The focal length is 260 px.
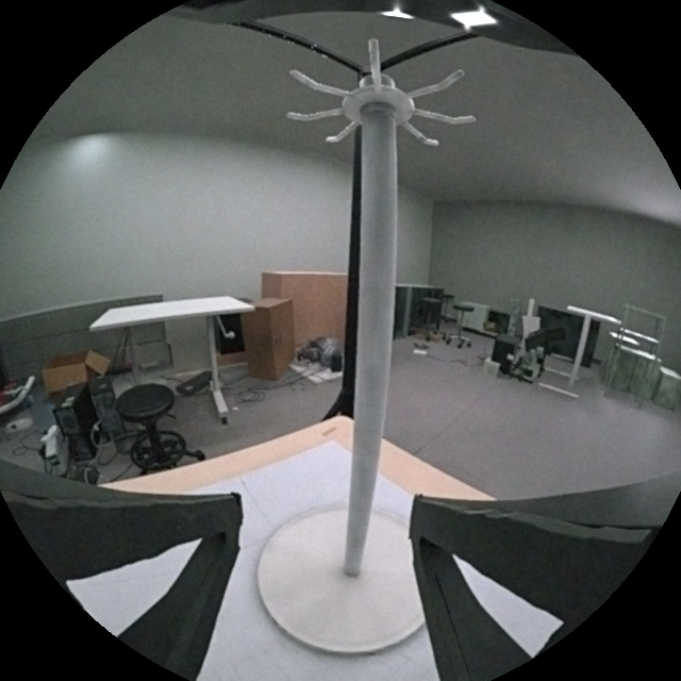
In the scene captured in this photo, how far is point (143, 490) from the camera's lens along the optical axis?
28.9cm

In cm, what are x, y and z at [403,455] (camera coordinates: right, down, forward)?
(12.5, 22.8, 46.2)

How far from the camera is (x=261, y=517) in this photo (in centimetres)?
28.3

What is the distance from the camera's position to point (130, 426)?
1.27m

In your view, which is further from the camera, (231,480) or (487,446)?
(487,446)

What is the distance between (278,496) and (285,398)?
165.0 cm

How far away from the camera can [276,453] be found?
45.3cm

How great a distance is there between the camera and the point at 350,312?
1.28 meters

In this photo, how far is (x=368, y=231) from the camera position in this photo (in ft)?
0.39

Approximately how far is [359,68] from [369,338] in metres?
1.66

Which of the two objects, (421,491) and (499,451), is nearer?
(421,491)

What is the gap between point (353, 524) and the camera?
16.9 centimetres

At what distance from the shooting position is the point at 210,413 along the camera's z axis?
1.61m

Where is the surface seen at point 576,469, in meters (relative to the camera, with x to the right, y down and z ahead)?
(1.518, 0.833, 0.997)

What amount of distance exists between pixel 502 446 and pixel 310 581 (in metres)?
1.67

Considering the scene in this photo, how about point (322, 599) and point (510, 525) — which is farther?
point (322, 599)

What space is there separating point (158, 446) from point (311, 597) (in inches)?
46.64

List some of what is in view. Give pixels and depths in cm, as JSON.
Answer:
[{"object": "white hook stand", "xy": [359, 561], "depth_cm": 18.8}]
